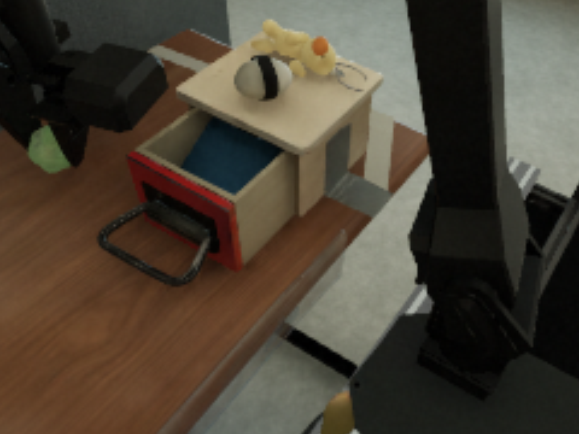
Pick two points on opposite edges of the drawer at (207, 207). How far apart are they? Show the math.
Real span ≈ 13.8 cm
Edges: (130, 171), (269, 237)
Apparent span = √((269 - 130)² + (237 - 171)²) = 154 px
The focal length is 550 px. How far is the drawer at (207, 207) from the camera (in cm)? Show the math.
Depth = focal length × real span / apparent span = 550 × 13.8 / 154 = 49.3 cm
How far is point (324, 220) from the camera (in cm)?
57.3
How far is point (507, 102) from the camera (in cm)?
190.2
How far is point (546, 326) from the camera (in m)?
0.540
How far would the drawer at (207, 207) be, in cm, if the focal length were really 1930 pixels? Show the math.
Depth = focal length × real span / apparent span = 1930 × 13.8 / 154 = 172.9 cm
